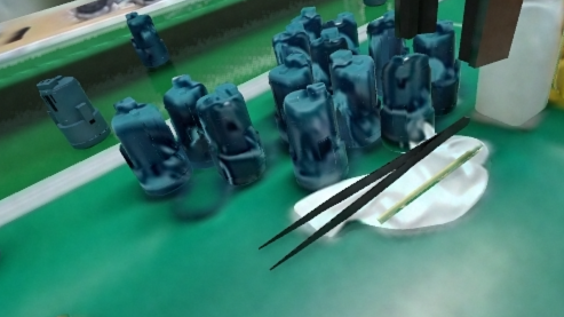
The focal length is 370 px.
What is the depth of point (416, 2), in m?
0.21
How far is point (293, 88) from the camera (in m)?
0.30
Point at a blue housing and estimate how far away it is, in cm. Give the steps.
Location: (407, 123)
Opposite edges: (382, 102), (432, 102)
Span in the image = 432 − 382 = 50 px
Actual span ≈ 3.9 cm
Distance from the camera = focal length × actual span ÷ span in the image = 370 × 3.9 ÷ 50 = 28.9 cm
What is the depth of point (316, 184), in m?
0.29
